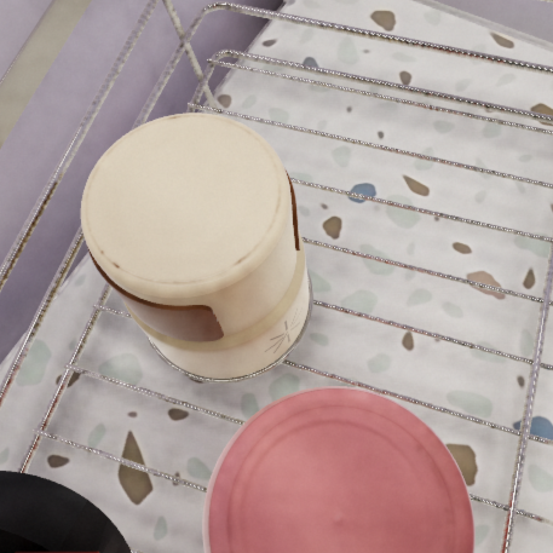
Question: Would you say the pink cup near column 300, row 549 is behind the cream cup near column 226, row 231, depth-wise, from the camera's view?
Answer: no

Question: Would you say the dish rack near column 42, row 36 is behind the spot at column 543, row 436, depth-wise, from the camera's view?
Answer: no

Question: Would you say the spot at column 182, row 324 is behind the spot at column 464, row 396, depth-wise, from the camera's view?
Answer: no

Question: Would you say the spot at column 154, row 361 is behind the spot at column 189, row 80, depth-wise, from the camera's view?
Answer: no

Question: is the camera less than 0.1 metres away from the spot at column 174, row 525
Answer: no

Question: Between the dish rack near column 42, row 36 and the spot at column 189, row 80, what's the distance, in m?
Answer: ~0.165 metres

